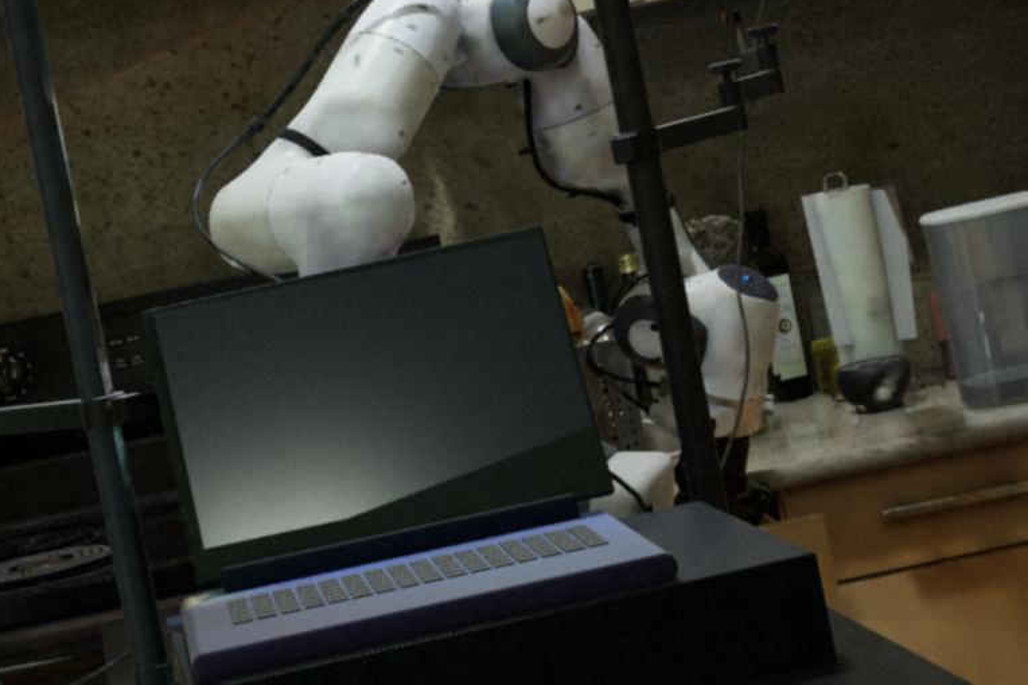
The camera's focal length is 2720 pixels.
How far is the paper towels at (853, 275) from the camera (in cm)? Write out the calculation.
Actual size ≈ 12.4 cm
Edges: (820, 283), (909, 263)
Size in pixels = √((909 - 820)² + (283 - 263)²) = 91 px
Depth = focal length · actual size / size in pixels = 2720 · 12.4 / 91 = 370.6 cm
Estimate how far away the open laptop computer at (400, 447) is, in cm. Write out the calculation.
Actual size ≈ 35.9 cm
Edges: (179, 496), (591, 405)
Size in pixels = √((591 - 179)² + (496 - 405)²) = 422 px
Depth = focal length · actual size / size in pixels = 2720 · 35.9 / 422 = 231.4 cm
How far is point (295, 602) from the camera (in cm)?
215.8
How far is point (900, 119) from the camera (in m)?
3.843
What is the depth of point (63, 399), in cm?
367.5
